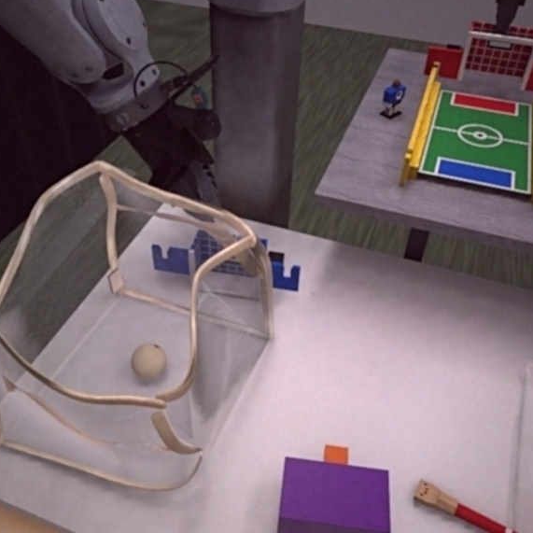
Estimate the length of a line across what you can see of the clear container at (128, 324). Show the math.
Actual span ≈ 28.4 cm
Endpoints: (64, 464), (188, 198)
Apparent span = √((188 − 64)² + (464 − 198)²) = 293 px
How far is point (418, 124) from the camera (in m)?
0.72
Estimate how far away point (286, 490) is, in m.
0.53
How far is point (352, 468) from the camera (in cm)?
54.3
